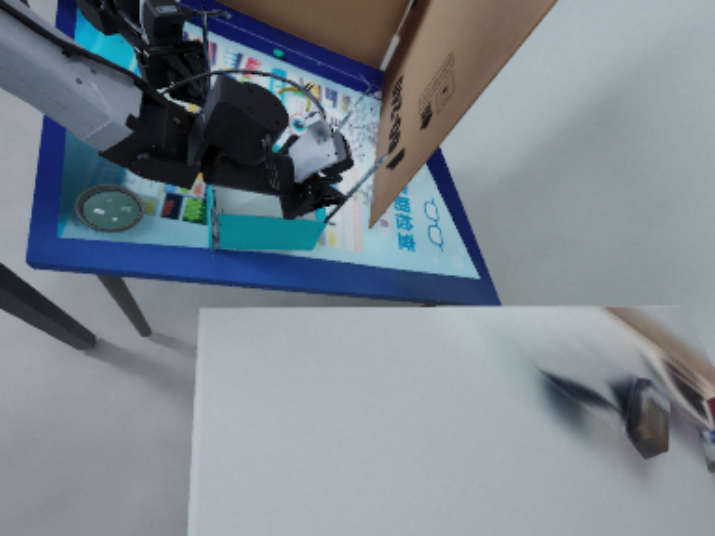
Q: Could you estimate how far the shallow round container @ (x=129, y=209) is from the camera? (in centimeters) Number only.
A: 54.9
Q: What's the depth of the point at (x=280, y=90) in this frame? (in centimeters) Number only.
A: 81.0
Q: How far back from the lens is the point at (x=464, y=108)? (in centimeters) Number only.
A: 48.3
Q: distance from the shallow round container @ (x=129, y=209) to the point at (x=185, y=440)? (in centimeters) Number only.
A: 85.8
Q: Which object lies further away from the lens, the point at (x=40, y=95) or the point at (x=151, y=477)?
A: point at (x=151, y=477)
